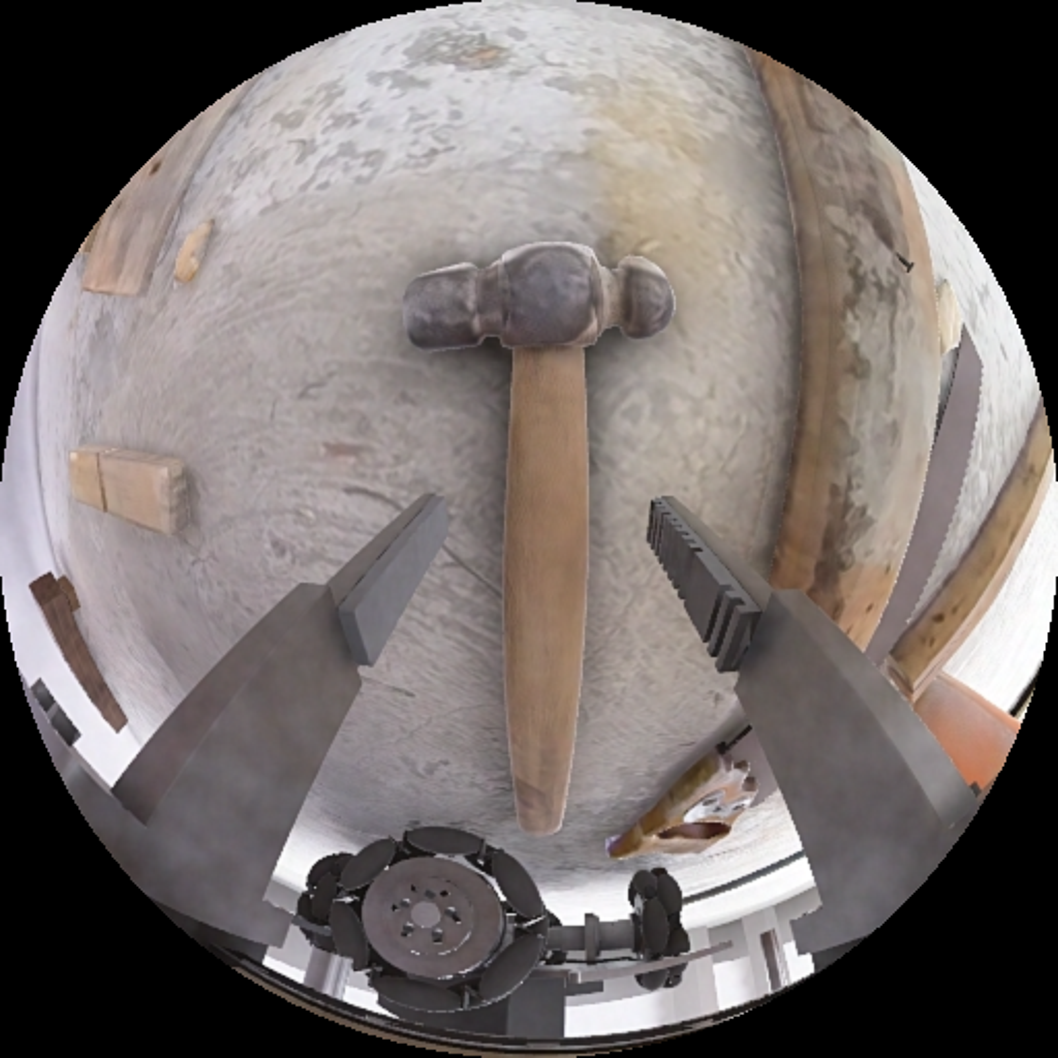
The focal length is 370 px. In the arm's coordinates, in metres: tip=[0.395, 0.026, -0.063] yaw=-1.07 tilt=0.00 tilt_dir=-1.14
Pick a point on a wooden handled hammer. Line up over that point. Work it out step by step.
Wooden handled hammer: at (577, 304)
Where the gripper would land: (548, 504)
Offset right in the image ≈ 0.007 m
Offset up in the image ≈ 0.057 m
Image right, in the arm's axes = (cos(yaw), sin(yaw)) = (cos(-1.07), sin(-1.07)) = (0.480, -0.877)
Image up, in the arm's axes = (-sin(yaw), cos(yaw)) = (0.877, 0.480)
Move = offset right × image right + offset up × image up = 0.007 × (0.480, -0.877) + 0.057 × (0.877, 0.480) = (0.053, 0.021) m
Goal = tip + move = (0.395, 0.026) + (0.053, 0.021) = (0.448, 0.047) m
Length of the move = √(0.053² + 0.021²) = 0.057 m
Lined up before moving (within 0.02 m)? 0.057 ≥ 0.02, so no
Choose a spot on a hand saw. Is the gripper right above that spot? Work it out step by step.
Hand saw: at (730, 792)
Where the gripper would land: (548, 504)
Offset right in the image ≈ 0.133 m
Offset up in the image ≈ -0.204 m
Image right, in the arm's axes = (cos(yaw), sin(yaw)) = (cos(-1.07), sin(-1.07)) = (0.480, -0.877)
Image up, in the arm's axes = (-sin(yaw), cos(yaw)) = (0.877, 0.480)
Move = offset right × image right + offset up × image up = 0.133 × (0.480, -0.877) + (-0.204) × (0.877, 0.480) = (-0.115, -0.215) m
Goal = tip + move = (0.395, 0.026) + (-0.115, -0.215) = (0.280, -0.189) m
Length of the move = √((-0.115)² + (-0.215)²) = 0.244 m
Lined up (within 0.02 m)? 0.244 ≥ 0.02, so no
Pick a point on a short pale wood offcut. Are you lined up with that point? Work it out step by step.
Short pale wood offcut: at (135, 476)
Where the gripper would land: (548, 504)
Offset right in the image ≈ -0.224 m
Offset up in the image ≈ 0.019 m
Image right, in the arm's axes = (cos(yaw), sin(yaw)) = (cos(-1.07), sin(-1.07)) = (0.480, -0.877)
Image up, in the arm's axes = (-sin(yaw), cos(yaw)) = (0.877, 0.480)
Move = offset right × image right + offset up × image up = -0.224 × (0.480, -0.877) + 0.019 × (0.877, 0.480) = (-0.091, 0.206) m
Goal = tip + move = (0.395, 0.026) + (-0.091, 0.206) = (0.304, 0.232) m
Length of the move = √((-0.091)² + 0.206²) = 0.225 m
Lined up (within 0.02 m)? 0.225 ≥ 0.02, so no
